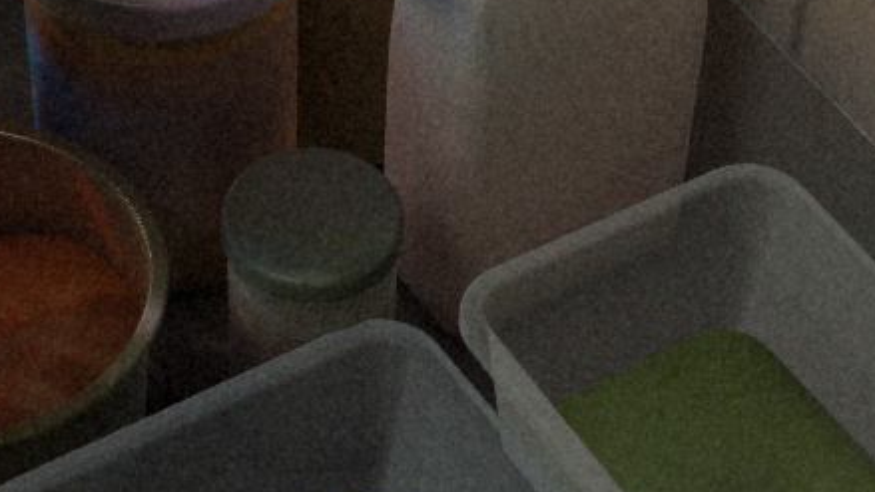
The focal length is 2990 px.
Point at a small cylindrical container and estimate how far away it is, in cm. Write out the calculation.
Pixel: (309, 263)
Edge pixels: (306, 147), (320, 338)
Apparent size = √((320 − 306)² + (338 − 147)²) = 192 px
Actual size ≈ 7.0 cm
Distance = focal length × actual size / apparent size = 2990 × 7.0 / 192 = 109.0 cm
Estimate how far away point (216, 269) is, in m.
1.154
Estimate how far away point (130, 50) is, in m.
1.059
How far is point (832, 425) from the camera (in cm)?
110.3
